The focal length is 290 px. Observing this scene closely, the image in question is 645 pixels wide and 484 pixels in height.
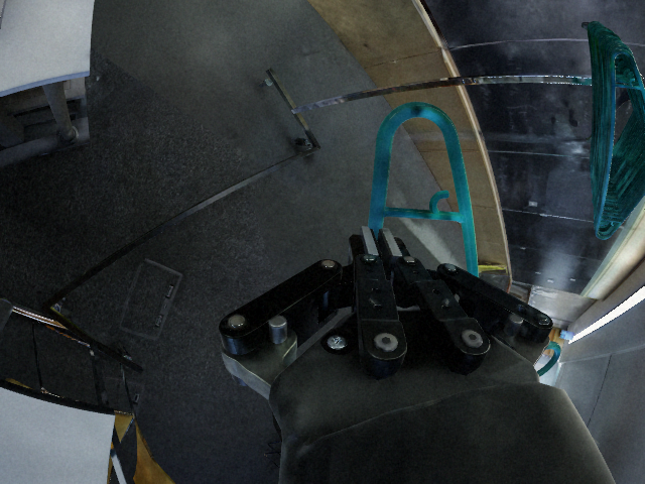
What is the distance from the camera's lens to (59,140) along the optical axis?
673 millimetres

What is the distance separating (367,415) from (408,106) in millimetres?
133

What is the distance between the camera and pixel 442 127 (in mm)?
133

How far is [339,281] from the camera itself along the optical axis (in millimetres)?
117

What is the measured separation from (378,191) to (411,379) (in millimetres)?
103

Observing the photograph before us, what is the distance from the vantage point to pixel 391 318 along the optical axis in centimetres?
8.1

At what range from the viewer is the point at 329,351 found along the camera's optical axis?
0.256ft

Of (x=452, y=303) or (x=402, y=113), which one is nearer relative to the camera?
(x=452, y=303)

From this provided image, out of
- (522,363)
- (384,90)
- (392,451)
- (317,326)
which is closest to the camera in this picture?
(392,451)

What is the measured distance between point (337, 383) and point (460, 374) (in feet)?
0.12

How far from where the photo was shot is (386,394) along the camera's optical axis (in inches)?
2.53

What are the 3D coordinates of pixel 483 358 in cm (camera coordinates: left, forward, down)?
(-4.4, 6.6, 3.2)

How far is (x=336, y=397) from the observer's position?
6.4cm

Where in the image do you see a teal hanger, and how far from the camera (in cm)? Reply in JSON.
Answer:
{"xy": [448, 133], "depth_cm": 13.3}

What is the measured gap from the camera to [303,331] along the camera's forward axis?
107mm

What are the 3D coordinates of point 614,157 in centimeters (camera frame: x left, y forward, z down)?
(-72.4, 42.8, -20.9)

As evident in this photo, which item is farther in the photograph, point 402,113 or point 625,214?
point 625,214
